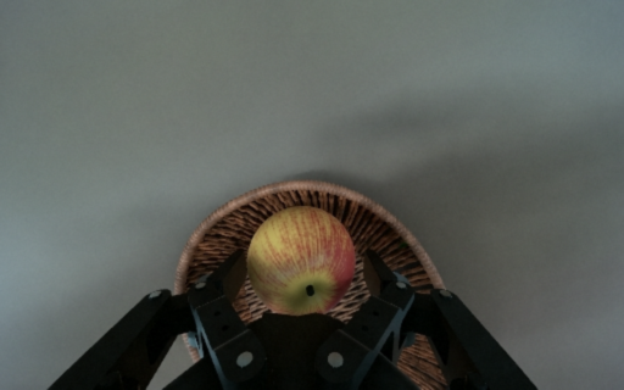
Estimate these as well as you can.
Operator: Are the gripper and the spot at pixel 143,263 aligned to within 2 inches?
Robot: No
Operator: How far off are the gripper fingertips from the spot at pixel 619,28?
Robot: 11.5 inches
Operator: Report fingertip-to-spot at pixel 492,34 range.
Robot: 8.6 inches
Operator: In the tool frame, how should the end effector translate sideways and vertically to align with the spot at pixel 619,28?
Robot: 9.2 inches to the right, 6.7 inches up
